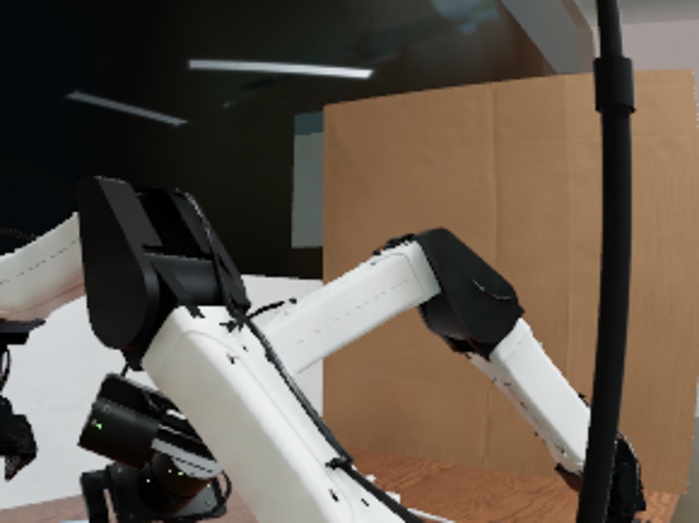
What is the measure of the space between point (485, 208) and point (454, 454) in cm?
51.7

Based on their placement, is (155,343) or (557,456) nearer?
(155,343)

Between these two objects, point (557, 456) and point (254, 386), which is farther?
point (557, 456)

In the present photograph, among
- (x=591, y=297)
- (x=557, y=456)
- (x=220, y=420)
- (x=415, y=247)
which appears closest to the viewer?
(x=220, y=420)

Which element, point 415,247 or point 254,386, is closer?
point 254,386

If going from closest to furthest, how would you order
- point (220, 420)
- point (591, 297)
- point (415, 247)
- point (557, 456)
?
point (220, 420) → point (415, 247) → point (557, 456) → point (591, 297)

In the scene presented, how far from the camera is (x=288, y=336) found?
595 millimetres

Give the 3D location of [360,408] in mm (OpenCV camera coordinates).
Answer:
(28, 332, 1558)

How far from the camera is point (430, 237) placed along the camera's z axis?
0.624 metres

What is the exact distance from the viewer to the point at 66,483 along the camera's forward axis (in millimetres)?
989

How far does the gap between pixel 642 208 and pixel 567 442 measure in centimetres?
72.1

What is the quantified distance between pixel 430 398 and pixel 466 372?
4.05 inches

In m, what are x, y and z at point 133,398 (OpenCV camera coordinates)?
(-0.180, 0.115, 0.556)

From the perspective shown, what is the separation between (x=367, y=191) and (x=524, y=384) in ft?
3.130

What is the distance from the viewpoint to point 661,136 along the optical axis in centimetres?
124.8

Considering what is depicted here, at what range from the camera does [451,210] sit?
1468mm

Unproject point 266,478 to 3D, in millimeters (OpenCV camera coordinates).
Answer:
(-43, 117, 360)

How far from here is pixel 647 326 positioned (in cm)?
124.6

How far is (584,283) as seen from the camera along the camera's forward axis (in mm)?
1310

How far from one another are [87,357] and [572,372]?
899mm

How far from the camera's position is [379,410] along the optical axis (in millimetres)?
1532

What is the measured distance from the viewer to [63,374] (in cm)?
100.2

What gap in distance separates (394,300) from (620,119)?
10.10 inches
